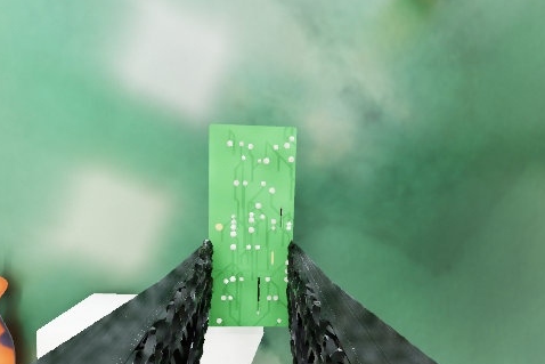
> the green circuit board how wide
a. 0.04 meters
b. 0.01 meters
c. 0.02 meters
a
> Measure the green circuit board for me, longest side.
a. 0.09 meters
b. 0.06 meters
a
